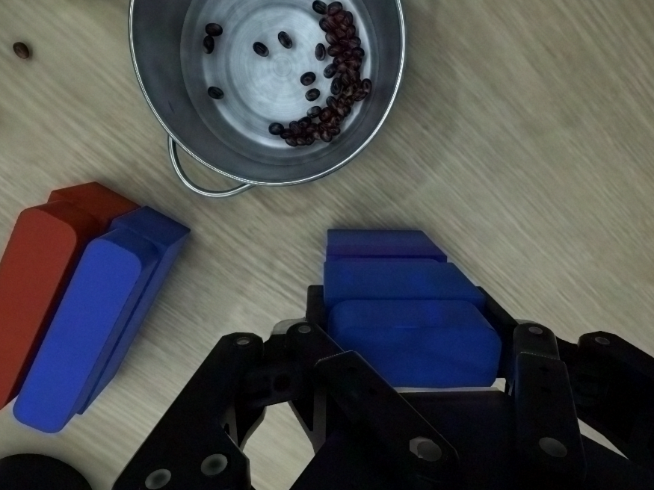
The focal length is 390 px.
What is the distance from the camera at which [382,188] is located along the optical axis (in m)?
0.24

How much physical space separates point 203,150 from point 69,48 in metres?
0.11

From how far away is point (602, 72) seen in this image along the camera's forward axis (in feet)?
0.73

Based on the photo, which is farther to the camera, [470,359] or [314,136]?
[314,136]

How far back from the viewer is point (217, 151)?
0.673 ft

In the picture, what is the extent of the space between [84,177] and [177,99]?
0.287 feet

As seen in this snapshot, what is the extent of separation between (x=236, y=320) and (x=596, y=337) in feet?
0.69

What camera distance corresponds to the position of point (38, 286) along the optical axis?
7.77 inches

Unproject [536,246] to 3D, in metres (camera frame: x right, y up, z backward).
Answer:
(0.141, -0.001, -0.254)

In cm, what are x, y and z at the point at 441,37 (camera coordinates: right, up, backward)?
(6.6, 11.9, -21.9)

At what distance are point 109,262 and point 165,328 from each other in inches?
3.56

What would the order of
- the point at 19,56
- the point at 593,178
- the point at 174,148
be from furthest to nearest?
the point at 593,178
the point at 19,56
the point at 174,148

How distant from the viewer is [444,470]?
0.07m

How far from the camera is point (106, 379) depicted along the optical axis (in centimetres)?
25.7

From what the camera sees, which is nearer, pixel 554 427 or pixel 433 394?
pixel 554 427

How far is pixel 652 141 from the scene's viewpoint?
23.5 cm

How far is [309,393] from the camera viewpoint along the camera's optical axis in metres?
0.12
